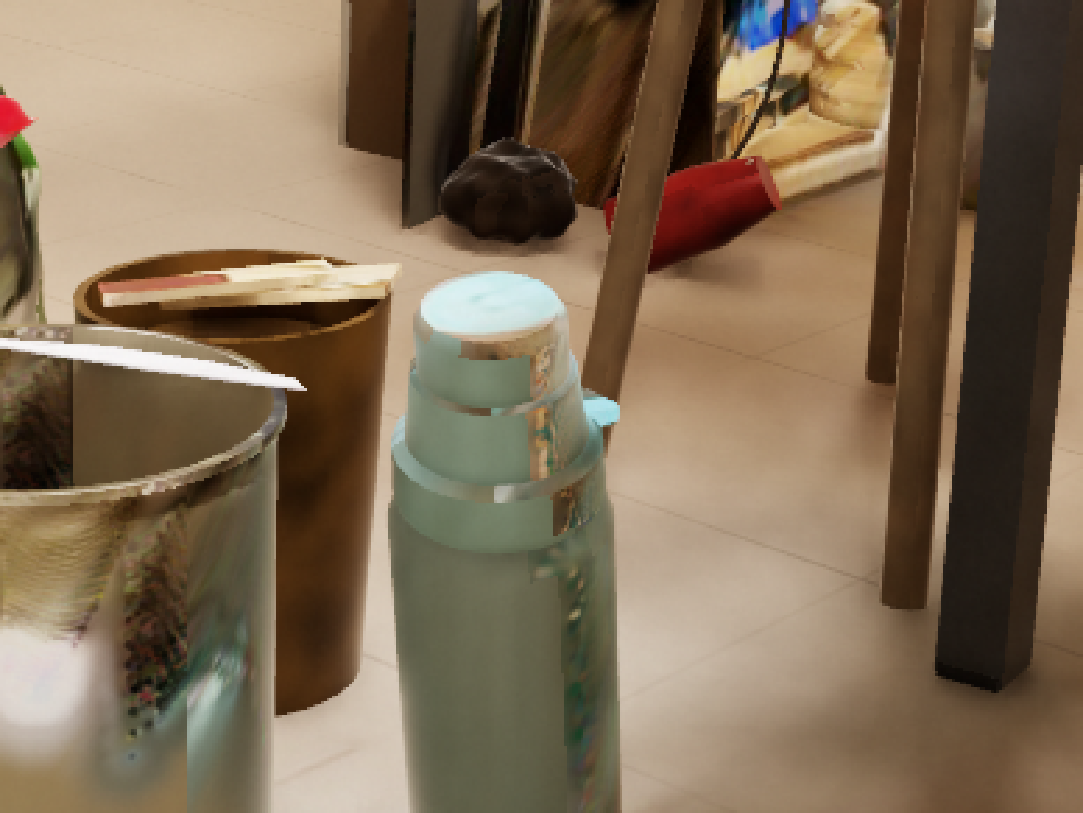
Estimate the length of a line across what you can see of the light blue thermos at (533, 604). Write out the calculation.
Real size ≈ 10.0 cm
Edge pixels: (393, 605), (616, 604)
Size in pixels = √((616 − 393)² + (605 − 604)²) = 223 px
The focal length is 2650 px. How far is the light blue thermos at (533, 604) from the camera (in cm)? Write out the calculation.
Depth = focal length × real size ÷ size in pixels = 2650 × 10.0 ÷ 223 = 118.8 cm
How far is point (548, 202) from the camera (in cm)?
227.7
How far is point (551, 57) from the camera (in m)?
2.45
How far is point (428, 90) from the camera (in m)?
2.33
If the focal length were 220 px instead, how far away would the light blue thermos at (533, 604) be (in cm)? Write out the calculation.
Depth = focal length × real size ÷ size in pixels = 220 × 10.0 ÷ 223 = 9.9 cm
